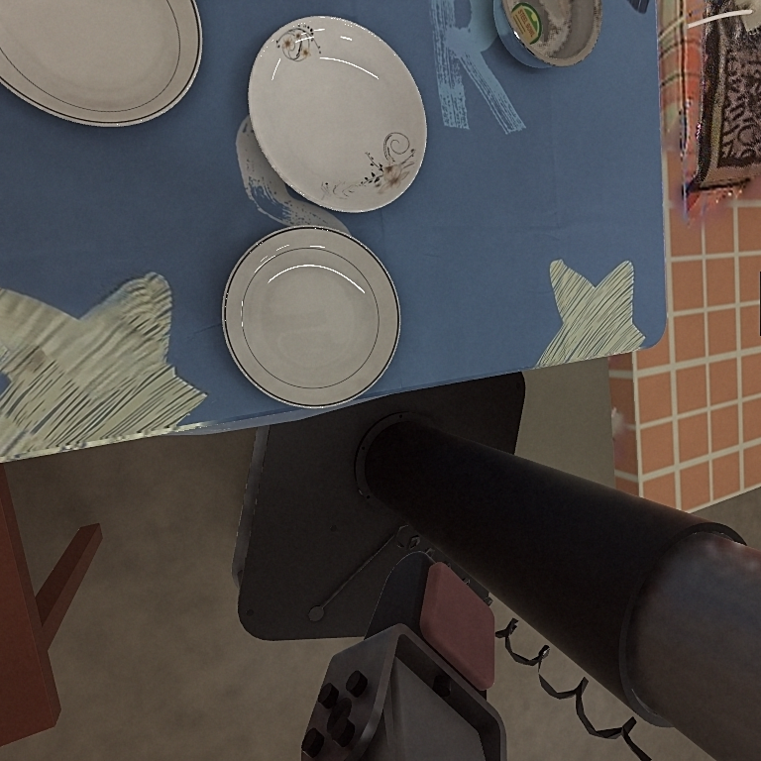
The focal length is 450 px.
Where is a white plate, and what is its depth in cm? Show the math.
Position in the image: (289, 286)
Edge pixels: (311, 225), (311, 407)
Size in pixels = 407 − 225 = 182 px
True size ≈ 17.2 cm
Distance from the camera = focal length × true size ÷ size in pixels = 450 × 17.2 ÷ 182 = 42.5 cm
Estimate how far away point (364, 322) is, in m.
0.470
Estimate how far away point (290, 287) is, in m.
0.442
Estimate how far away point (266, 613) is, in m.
0.810
